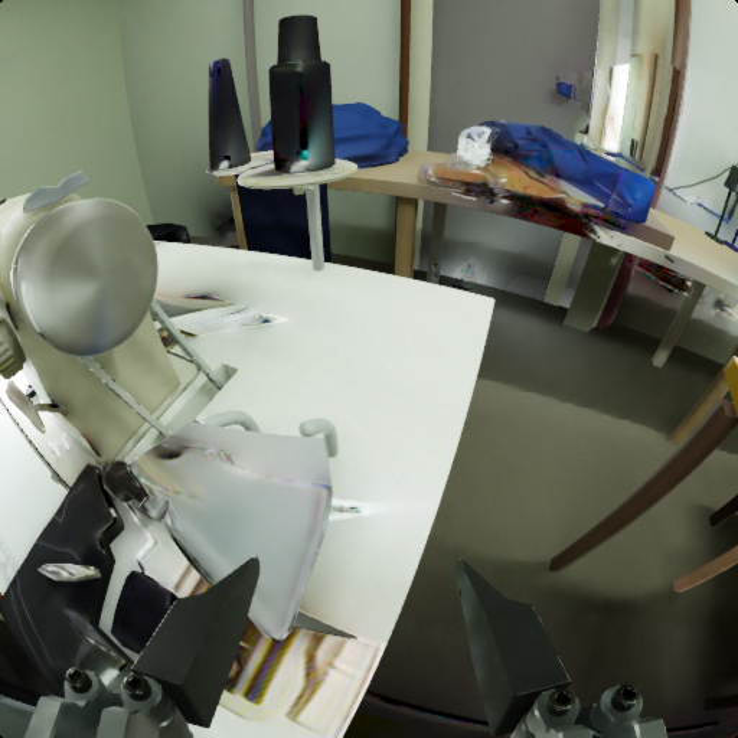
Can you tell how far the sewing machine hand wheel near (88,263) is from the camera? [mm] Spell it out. One hundred twenty-three millimetres
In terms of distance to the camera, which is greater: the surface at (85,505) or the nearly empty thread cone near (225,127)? The nearly empty thread cone near (225,127)
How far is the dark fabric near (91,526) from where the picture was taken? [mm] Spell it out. One hundred eighty-six millimetres
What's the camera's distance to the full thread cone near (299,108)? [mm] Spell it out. Two hundred thirty-four millimetres
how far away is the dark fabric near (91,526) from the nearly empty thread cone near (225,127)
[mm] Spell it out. Three hundred seventy-seven millimetres
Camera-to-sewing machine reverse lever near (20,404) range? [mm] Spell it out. One hundred eighty millimetres
